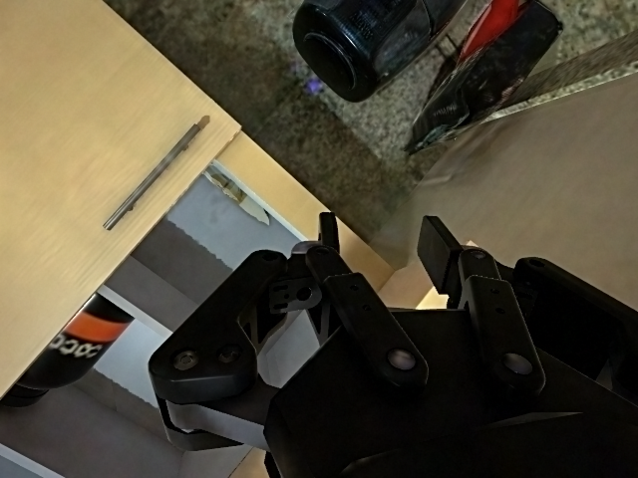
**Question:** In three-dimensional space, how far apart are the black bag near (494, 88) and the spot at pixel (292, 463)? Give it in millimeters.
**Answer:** 809 mm

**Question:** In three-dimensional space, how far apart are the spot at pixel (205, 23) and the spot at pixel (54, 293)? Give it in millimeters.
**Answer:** 672 mm

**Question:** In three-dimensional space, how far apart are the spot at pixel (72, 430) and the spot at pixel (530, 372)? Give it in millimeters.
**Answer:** 938 mm

